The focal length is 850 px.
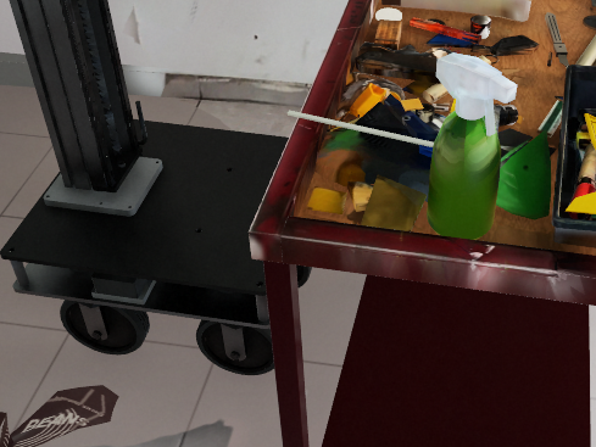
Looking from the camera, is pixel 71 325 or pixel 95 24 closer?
pixel 95 24

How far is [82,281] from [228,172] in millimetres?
366

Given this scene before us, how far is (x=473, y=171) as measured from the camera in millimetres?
860

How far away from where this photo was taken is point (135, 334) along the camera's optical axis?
6.112 feet

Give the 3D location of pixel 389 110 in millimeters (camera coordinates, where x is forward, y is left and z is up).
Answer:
(1062, -116, 143)

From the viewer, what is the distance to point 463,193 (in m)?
0.88

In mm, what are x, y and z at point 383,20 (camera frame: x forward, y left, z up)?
(1268, -129, 306)

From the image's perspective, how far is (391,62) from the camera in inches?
46.11

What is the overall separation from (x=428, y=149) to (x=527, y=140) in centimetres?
13.3

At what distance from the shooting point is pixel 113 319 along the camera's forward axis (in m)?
1.85

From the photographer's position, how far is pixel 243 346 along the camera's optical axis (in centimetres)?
177.3

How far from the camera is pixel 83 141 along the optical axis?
5.360 ft

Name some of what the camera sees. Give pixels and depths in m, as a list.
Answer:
- green spray bottle (468, 163): 0.856 m

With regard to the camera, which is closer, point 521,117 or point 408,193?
point 408,193

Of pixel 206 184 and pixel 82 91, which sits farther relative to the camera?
pixel 206 184

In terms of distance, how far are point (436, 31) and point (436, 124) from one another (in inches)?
10.65

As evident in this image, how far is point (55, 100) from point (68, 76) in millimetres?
102

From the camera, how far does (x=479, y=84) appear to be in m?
0.81
